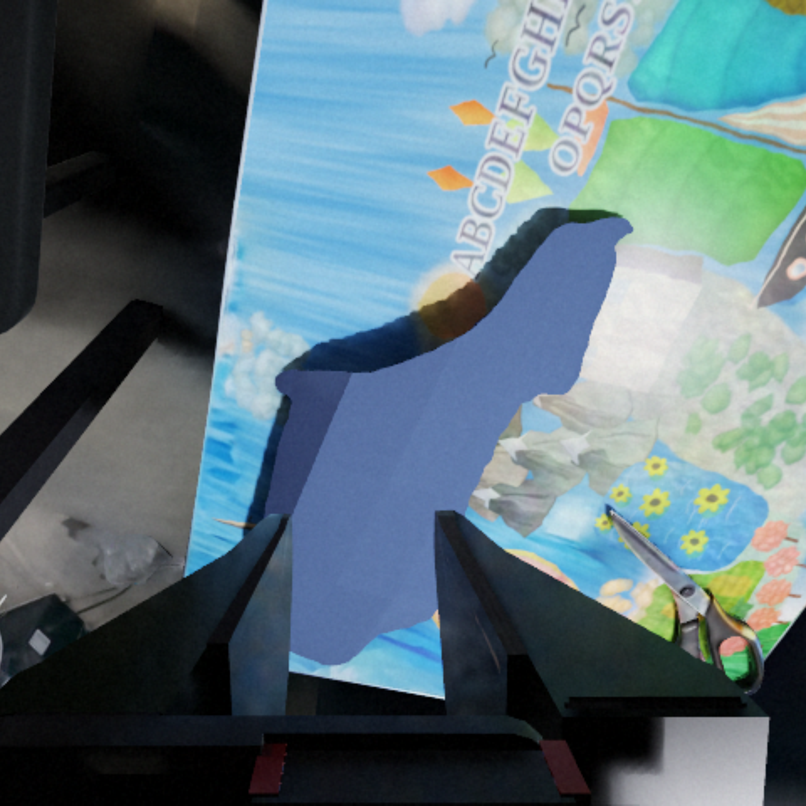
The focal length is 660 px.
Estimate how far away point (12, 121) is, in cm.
39.8
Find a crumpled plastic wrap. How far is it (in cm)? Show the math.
Position in the image: (130, 566)
Edge pixels: (112, 539), (150, 579)
Span in the image = √((150 - 112)² + (579 - 539)²) = 55 px
Actual span ≈ 9.5 cm
Distance = focal length · actual span / span in the image = 660 · 9.5 / 55 = 114.0 cm
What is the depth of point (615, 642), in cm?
8.7
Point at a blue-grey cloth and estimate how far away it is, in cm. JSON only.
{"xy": [432, 413], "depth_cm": 33.9}
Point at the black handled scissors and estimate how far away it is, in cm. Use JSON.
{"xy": [694, 598], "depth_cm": 41.8}
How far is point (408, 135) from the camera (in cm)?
30.2
